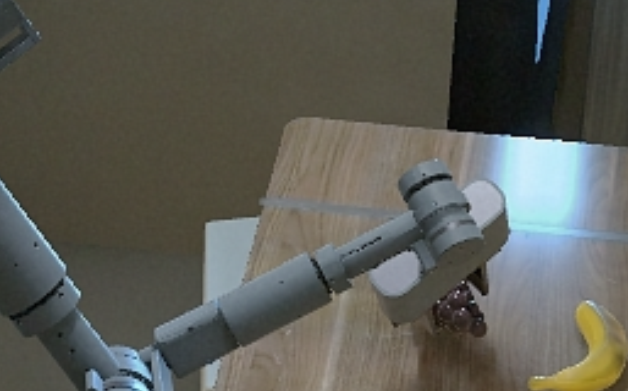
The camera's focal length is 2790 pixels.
**Question:** How far does the yellow toy banana @ column 575, row 382 lie from the point of view of this shot, in m?
**Answer:** 2.86

**Question:** Which of these two is further from the camera: the spot at pixel column 35, row 289, the spot at pixel column 292, row 167?
**Answer:** spot at pixel column 292, row 167

**Question:** Could you estimate how far the spot at pixel column 250, row 84 is from the camera, in m?
**Answer:** 4.64

**Question:** How far away from the viewer does the spot at pixel column 226, row 52 sit, in m?
**Answer:** 4.61

**Question:** From this vantage point, how far off is the spot at pixel column 546, row 155, in m?
**Answer:** 3.33

**Question:** the depth at the spot at pixel column 624, row 52, in m?
**Answer:** 4.63

**Question:** Please tell me the depth of the spot at pixel column 529, row 323 as seen from the camera. (Unit: m)
**Answer:** 3.00

**Question:** Using depth, how far is the yellow toy banana @ column 575, row 382 from the spot at pixel column 292, row 167, in m?
**Answer:** 0.56

